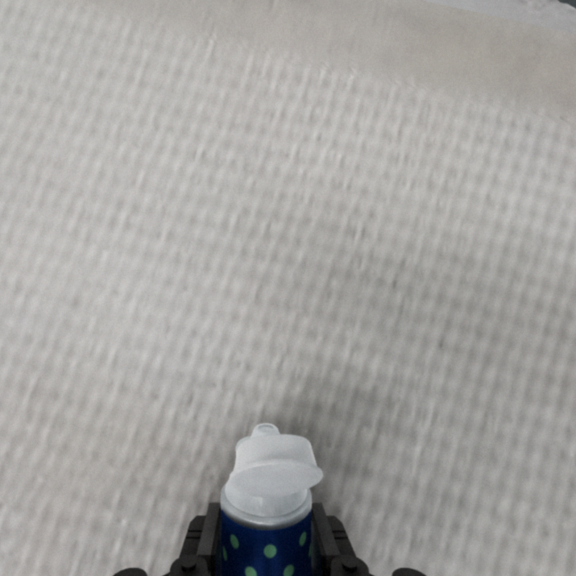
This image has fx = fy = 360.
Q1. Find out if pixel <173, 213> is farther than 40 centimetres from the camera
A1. no

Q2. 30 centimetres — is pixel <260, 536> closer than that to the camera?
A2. yes

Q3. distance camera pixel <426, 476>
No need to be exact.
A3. 20 centimetres

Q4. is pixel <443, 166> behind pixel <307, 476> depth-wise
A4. yes

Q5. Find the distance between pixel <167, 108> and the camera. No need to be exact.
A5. 19 centimetres

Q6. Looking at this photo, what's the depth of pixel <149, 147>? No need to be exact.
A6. 19 centimetres

